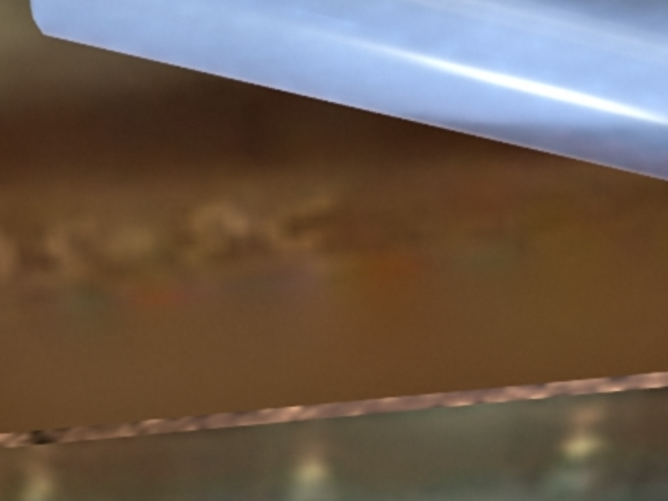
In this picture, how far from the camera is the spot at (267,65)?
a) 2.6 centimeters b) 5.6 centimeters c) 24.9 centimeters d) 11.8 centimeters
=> d
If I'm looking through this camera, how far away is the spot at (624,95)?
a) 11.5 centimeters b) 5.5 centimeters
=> a
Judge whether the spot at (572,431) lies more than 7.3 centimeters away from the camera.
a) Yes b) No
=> a
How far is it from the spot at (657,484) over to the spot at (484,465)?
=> 1.3 centimeters
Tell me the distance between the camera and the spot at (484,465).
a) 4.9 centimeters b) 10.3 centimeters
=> b
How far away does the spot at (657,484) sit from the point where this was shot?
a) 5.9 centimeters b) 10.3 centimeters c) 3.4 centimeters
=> b
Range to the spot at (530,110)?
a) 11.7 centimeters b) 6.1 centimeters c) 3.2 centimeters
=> a
